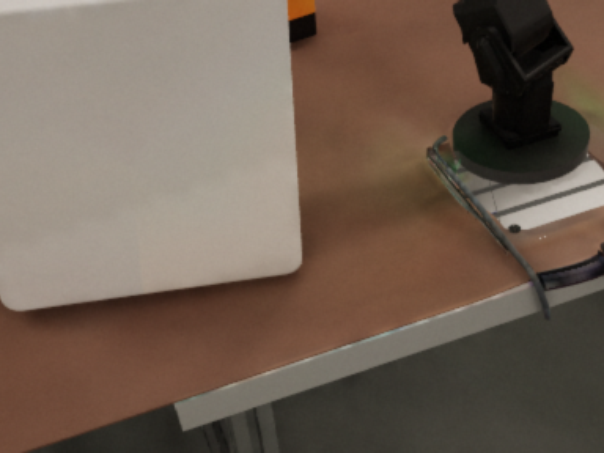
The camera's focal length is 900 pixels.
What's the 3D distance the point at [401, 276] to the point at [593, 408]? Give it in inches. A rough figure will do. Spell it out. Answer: thirty-seven inches
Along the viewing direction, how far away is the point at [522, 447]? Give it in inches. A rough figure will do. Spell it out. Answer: sixty-one inches
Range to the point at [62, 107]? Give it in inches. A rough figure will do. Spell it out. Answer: twenty-seven inches
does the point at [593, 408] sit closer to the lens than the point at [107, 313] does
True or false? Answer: false
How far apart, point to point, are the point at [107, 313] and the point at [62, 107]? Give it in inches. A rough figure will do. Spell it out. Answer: eight inches
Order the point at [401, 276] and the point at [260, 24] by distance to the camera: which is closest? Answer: the point at [260, 24]
